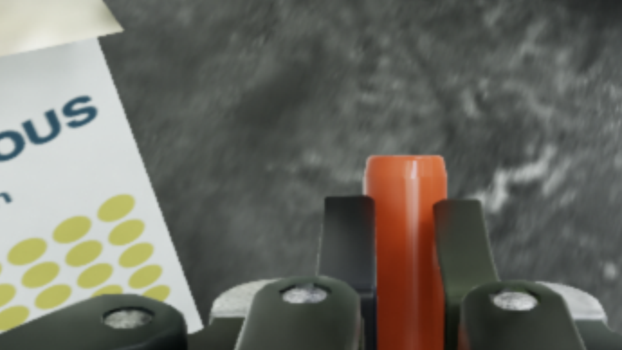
The z-distance from the camera to the spot at (292, 166) is 15.8 inches.
As far as I can tell, the spot at (190, 119) is 16.3 inches from the camera.
The distance between the lens and the spot at (357, 276) is 5.7 inches.
In camera coordinates, the spot at (410, 258) has a depth of 6.8 inches.
The spot at (354, 202) appears at a camera distance of 6.8 inches.
From where the picture was taken, the spot at (426, 262) is about 6.8 inches away.
Between the spot at (563, 210) and the spot at (410, 258), the distance is 8.8 inches.
